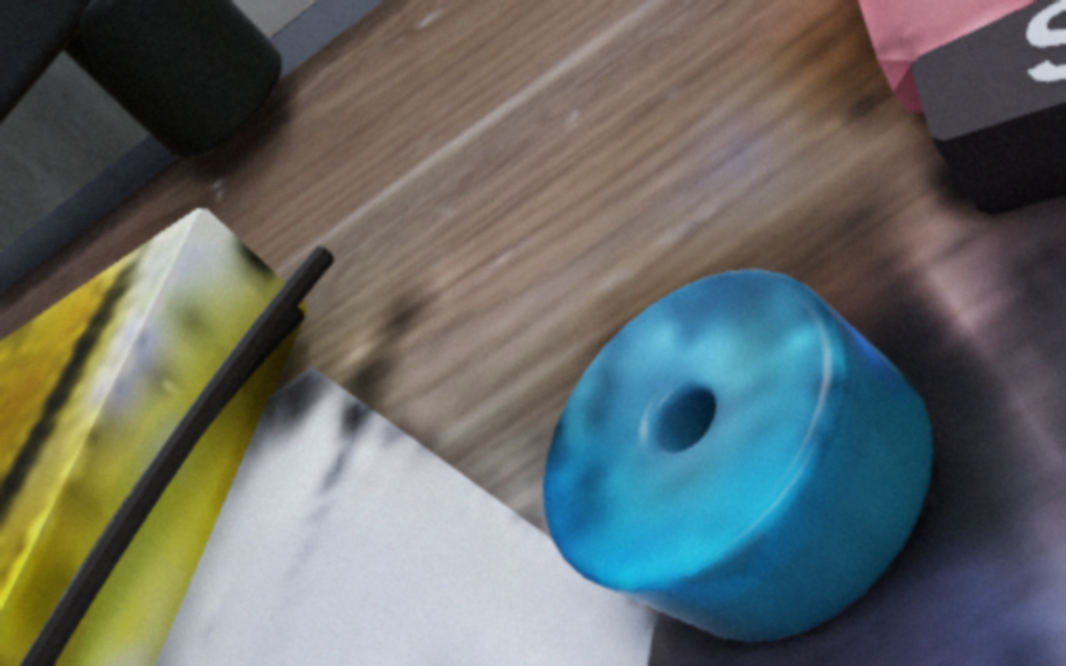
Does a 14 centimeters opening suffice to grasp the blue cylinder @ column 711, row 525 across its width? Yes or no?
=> Yes.
